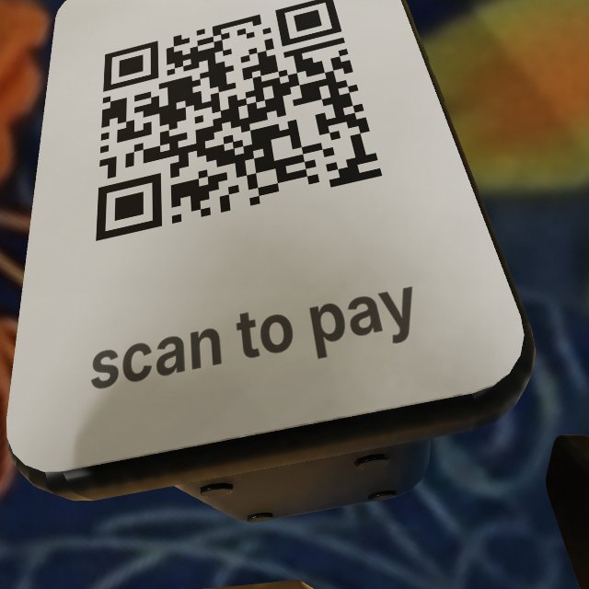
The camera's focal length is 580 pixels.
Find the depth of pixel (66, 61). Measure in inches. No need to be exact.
6 in
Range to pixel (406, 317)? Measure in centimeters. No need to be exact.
10 cm
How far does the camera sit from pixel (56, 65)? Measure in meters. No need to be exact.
0.16 m
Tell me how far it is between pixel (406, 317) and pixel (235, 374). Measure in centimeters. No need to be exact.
3 cm
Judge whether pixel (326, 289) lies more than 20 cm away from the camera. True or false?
false
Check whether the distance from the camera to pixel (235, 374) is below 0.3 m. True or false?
true
